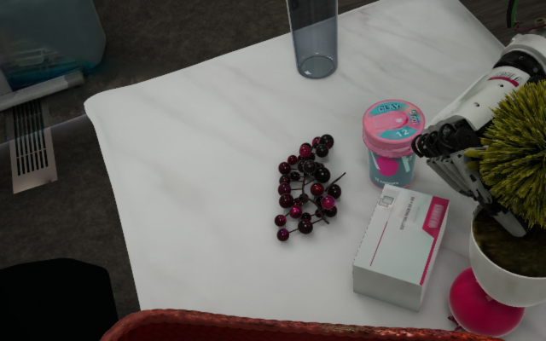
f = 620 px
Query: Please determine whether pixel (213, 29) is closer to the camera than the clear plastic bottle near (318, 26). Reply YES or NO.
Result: NO
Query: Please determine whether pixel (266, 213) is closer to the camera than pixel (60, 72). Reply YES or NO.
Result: YES
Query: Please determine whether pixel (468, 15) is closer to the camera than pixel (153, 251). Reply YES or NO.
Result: NO
